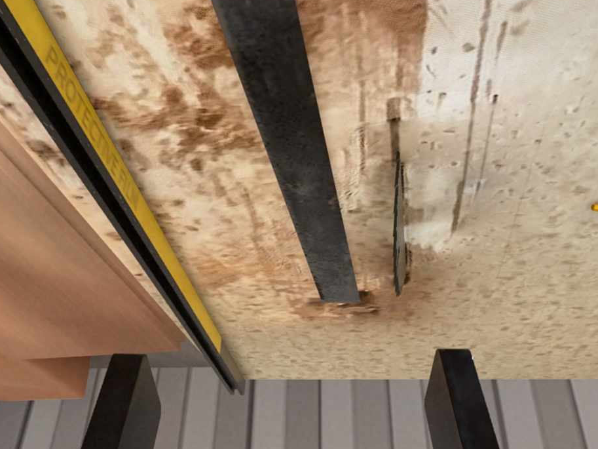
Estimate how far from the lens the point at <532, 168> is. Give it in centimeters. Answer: I'd estimate 49.6 centimeters.
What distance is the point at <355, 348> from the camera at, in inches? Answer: Its depth is about 37.0 inches.
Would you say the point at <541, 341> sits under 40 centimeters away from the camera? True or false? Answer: False.
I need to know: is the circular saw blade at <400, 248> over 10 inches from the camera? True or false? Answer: True.
